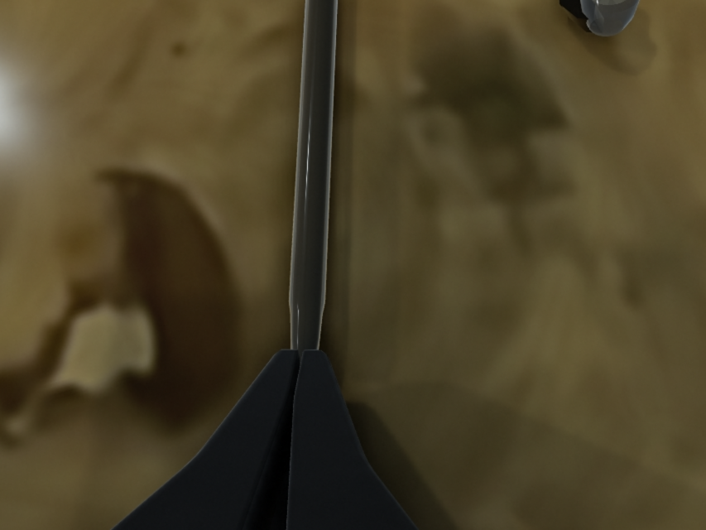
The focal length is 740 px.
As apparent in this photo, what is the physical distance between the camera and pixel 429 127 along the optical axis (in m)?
0.130

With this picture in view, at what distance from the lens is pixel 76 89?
13.4cm

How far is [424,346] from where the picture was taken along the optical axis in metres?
0.119

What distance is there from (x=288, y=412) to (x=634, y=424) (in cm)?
5.7

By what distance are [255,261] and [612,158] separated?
0.209 feet

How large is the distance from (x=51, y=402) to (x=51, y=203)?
0.034 meters

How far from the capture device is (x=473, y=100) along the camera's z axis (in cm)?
13.1

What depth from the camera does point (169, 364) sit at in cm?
11.9

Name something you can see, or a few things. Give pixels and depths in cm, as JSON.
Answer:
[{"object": "ink refill", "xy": [315, 68], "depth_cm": 12.4}]

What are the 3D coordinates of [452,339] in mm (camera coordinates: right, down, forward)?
(16, 12, 119)

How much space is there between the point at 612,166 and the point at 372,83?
0.044 meters

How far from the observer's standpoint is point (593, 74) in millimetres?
133

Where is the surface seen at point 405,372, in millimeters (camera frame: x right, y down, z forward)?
(8, 17, 118)

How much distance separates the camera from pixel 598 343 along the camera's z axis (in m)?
0.118

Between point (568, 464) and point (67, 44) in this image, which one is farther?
point (67, 44)

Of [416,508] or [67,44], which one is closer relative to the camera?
[416,508]

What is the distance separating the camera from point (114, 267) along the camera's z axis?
0.405ft
